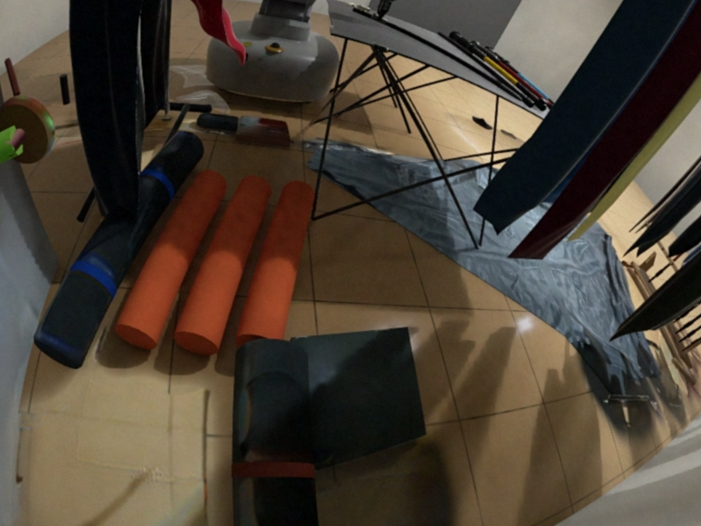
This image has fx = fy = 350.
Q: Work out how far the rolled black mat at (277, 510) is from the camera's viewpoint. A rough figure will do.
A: The depth is 38 centimetres.
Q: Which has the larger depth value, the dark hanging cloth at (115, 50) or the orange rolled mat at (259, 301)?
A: I think the orange rolled mat.
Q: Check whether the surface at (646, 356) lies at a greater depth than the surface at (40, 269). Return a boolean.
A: true
